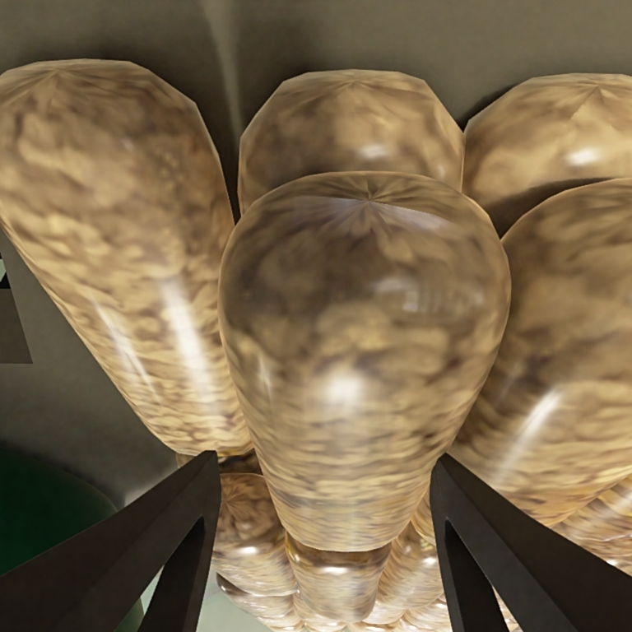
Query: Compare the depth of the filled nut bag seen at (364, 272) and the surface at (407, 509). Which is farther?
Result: The surface at (407, 509).
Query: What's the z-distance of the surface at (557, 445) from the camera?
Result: Roughly 8.5 cm.
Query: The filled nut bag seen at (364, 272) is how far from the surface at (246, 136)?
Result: Roughly 4.6 cm.
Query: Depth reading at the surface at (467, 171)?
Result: Roughly 9.2 cm.
